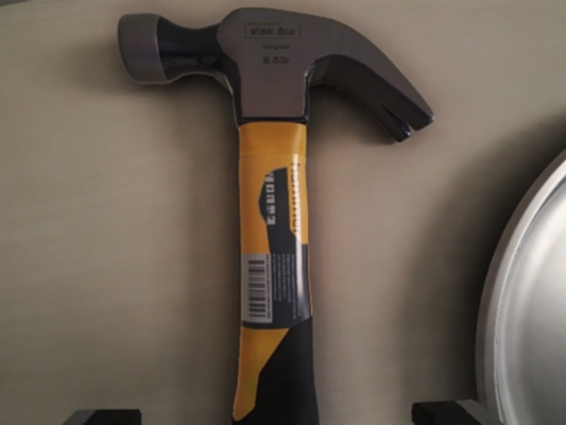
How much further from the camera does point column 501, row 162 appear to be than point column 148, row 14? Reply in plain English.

The depth gap between point column 148, row 14 and the farther point column 501, row 162 is 2.7 cm.

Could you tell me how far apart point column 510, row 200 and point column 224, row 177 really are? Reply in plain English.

distance from point column 510, row 200 to point column 224, row 177 is roughly 11.7 cm

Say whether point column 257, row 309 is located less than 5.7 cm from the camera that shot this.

no

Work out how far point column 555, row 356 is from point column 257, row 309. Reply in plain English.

Measured point to point, point column 555, row 356 and point column 257, row 309 are 12.3 cm apart.

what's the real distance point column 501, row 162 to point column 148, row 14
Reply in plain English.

Point column 501, row 162 and point column 148, row 14 sit about 14.7 cm from each other.

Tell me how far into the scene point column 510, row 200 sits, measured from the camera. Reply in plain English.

The photo places point column 510, row 200 at a depth of 13.2 cm.

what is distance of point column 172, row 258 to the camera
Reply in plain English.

The estimated depth of point column 172, row 258 from the camera is 12.2 cm.

